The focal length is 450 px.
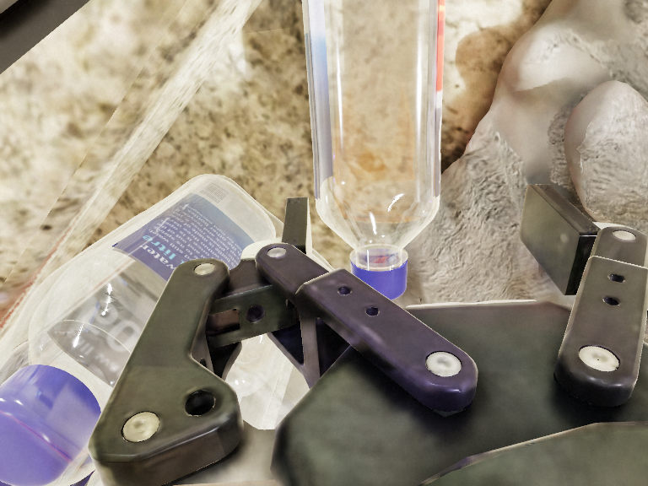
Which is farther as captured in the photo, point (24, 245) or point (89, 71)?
point (24, 245)

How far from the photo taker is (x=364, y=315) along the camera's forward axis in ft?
0.286

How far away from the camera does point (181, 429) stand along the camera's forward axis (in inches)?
2.80

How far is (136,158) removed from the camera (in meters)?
0.258

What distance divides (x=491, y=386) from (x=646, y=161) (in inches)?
6.03

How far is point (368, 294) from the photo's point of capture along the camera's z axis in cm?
9.4

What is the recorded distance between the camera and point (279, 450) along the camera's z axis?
72 mm

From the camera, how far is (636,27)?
0.651 ft

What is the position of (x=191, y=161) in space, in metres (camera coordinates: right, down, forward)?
(-0.081, -0.050, 0.276)

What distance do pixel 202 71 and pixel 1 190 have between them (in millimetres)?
118

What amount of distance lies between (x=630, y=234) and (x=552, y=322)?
0.044m

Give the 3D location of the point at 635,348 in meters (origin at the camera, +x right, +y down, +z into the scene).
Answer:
(0.052, 0.018, 0.076)

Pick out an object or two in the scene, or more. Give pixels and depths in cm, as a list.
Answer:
- water bottle [375, 204]: 20.6 cm

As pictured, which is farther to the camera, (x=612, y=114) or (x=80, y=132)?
(x=612, y=114)

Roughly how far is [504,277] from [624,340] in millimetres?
186

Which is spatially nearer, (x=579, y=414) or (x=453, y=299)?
(x=579, y=414)

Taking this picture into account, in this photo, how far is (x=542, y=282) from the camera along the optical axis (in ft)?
0.814

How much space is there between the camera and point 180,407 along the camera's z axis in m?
0.075
